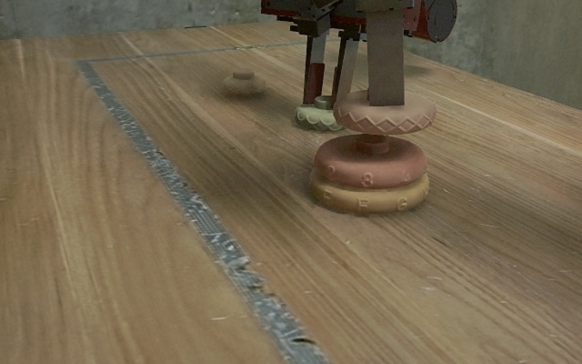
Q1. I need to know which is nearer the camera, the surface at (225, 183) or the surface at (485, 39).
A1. Pretty sure it's the surface at (225, 183).

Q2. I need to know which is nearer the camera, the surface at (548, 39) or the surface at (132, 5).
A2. Pretty sure it's the surface at (132, 5).

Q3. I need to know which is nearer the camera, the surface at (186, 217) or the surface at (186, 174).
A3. Pretty sure it's the surface at (186, 217).

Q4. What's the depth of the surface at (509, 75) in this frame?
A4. Roughly 62.7 in.

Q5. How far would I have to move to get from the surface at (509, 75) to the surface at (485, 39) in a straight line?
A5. Just about 5.0 in.

